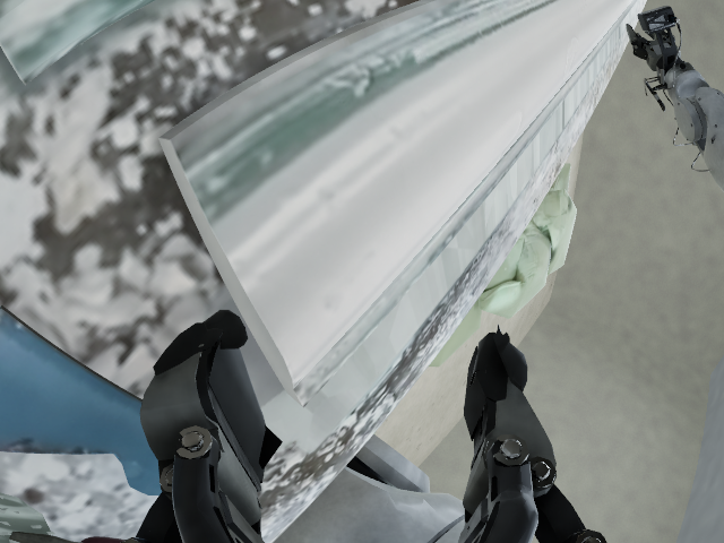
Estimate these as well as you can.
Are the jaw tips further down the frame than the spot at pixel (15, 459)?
No.
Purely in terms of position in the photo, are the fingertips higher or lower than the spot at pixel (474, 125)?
In the photo, the fingertips appear lower than the spot at pixel (474, 125).
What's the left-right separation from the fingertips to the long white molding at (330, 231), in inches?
It's 0.4 in to the left.
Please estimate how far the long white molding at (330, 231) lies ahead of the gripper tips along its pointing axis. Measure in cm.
The long white molding at (330, 231) is 1.7 cm ahead.
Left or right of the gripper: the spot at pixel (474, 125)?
Right, that's it.
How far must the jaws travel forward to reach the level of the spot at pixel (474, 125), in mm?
Still 81 mm.
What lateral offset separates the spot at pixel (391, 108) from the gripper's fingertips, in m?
0.011 m to the right or so.
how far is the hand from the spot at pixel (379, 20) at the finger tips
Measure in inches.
About 4.7 in from the spot at pixel (379, 20).
